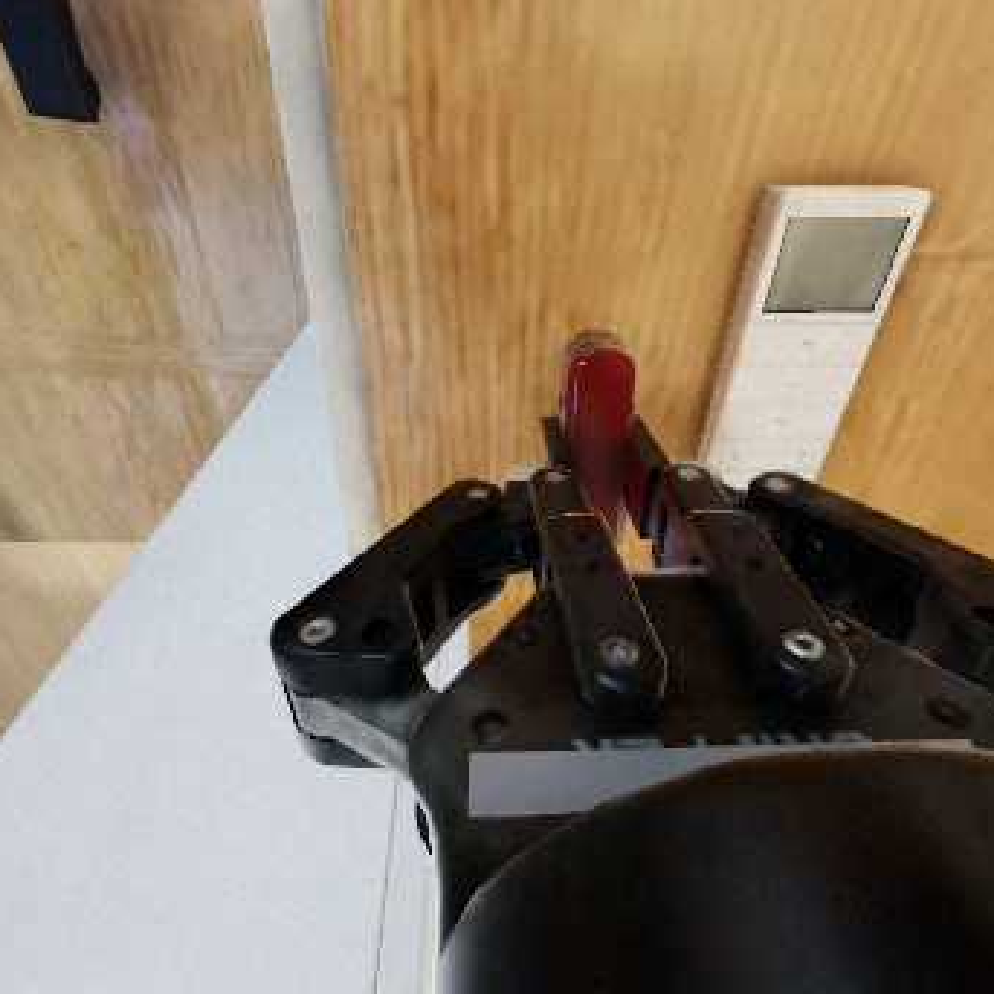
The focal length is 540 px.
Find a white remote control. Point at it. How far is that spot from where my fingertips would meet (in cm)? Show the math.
Where the fingertips would meet: pixel (591, 443), depth ≈ 17.1 cm
White remote control: pixel (801, 360), depth ≈ 17.4 cm
Ahead = object depth - fingertip depth = 17.4 - 17.1 = 0.3 cm
Right of the fingertips ≈ 6.9 cm
Down from the fingertips ≈ -2.7 cm
Distance = √(ahead² + right² + down²) = √(0.3² + 6.9² + (-2.7)²) = 7.4 cm
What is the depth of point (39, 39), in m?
0.61
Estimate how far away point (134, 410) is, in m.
1.00
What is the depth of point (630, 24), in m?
0.14
